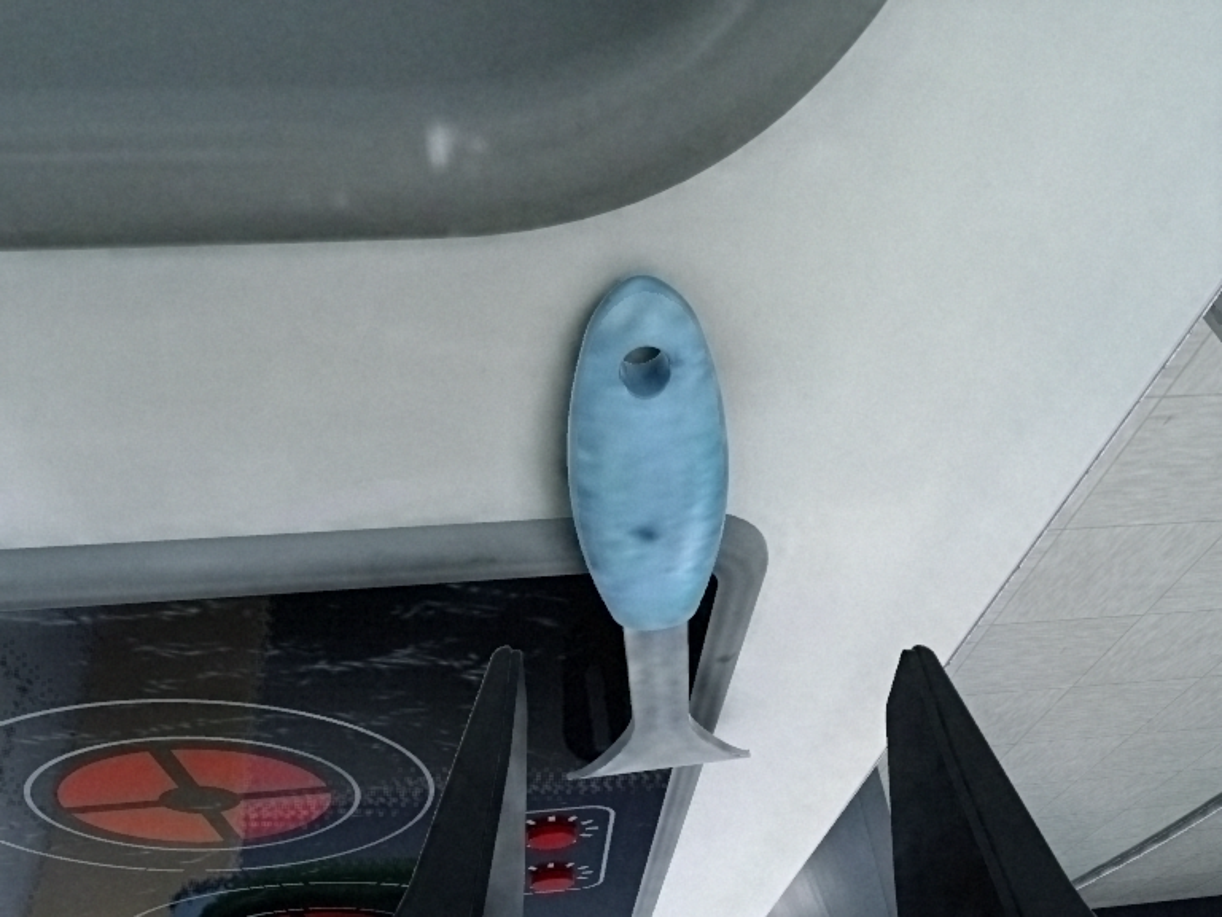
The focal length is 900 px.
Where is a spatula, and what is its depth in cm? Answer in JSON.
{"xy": [648, 487], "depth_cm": 10.5}
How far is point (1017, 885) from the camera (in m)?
0.076
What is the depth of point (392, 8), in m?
0.089
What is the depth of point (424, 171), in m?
0.077
